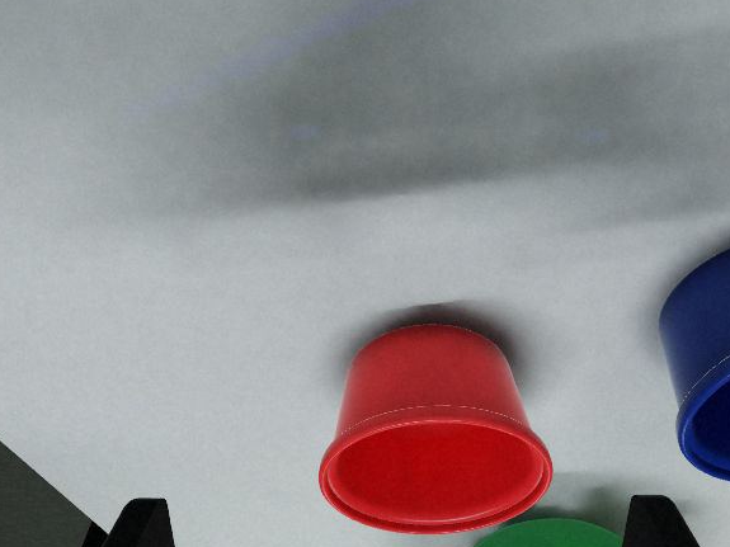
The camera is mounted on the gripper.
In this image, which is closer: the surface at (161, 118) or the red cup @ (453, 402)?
the surface at (161, 118)
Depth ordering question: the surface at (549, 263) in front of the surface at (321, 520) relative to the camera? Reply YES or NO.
YES
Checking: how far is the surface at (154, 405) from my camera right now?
22.2 centimetres
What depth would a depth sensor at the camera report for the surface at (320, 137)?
14.2 centimetres
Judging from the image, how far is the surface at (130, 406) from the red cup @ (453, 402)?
12.8 centimetres
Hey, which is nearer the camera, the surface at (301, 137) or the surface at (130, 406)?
the surface at (301, 137)
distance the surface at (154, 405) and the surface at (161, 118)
12.2 centimetres
